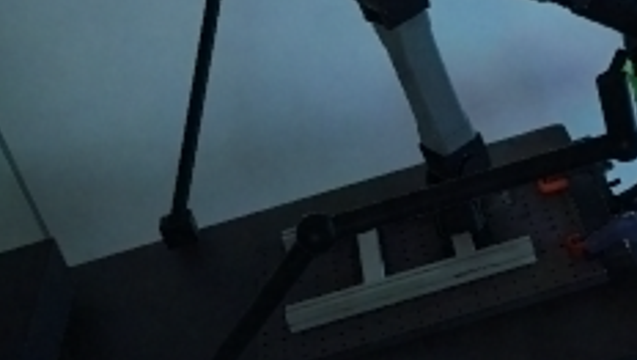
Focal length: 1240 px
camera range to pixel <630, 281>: 1.51 meters.
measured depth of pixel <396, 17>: 1.48 meters.
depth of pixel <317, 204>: 1.93 meters.
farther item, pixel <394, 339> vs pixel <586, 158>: Pixel <394, 339>.
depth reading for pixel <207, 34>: 1.97 meters.
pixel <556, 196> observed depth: 1.72 meters.
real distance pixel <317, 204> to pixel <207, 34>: 0.32 meters.
